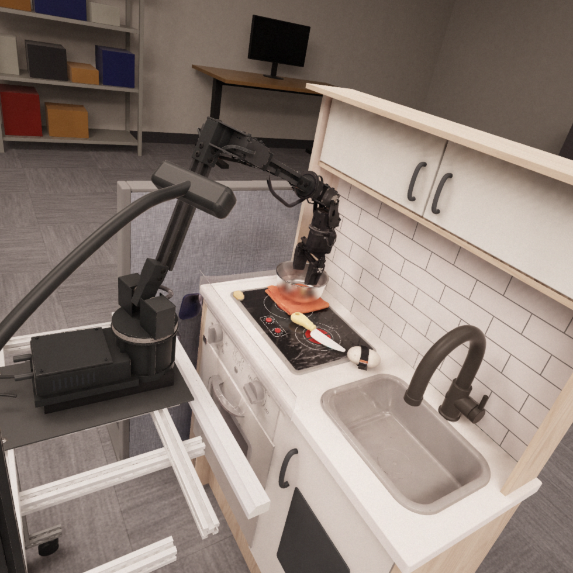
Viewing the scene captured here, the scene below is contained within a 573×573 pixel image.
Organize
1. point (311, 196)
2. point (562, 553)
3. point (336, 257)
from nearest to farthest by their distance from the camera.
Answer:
point (311, 196) → point (336, 257) → point (562, 553)

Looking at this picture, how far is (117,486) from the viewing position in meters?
1.251

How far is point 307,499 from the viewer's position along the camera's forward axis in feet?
2.388

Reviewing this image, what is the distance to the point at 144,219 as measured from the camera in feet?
3.083

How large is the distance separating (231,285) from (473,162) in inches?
22.42

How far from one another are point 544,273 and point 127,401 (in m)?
0.592

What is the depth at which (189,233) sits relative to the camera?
100.9cm

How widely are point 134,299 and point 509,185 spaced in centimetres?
53.0

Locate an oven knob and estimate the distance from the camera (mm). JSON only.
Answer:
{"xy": [258, 390], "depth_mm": 807}

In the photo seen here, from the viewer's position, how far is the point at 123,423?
119.5 centimetres

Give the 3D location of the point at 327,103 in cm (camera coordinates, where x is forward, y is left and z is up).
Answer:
(87.5, -8.0, 35.4)

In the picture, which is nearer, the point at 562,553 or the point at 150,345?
the point at 150,345

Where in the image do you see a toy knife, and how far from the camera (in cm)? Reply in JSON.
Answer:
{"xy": [324, 338], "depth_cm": 88.2}

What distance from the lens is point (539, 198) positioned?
56.0 centimetres

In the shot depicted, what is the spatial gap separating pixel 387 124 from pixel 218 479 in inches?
33.20

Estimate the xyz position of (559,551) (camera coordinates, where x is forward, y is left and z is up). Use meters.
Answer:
(1.306, -0.783, -0.759)

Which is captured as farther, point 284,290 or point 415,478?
point 284,290

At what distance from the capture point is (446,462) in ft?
2.434

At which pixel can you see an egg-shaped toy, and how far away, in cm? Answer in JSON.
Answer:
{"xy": [361, 360], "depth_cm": 82.2}

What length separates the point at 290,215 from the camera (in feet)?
3.698
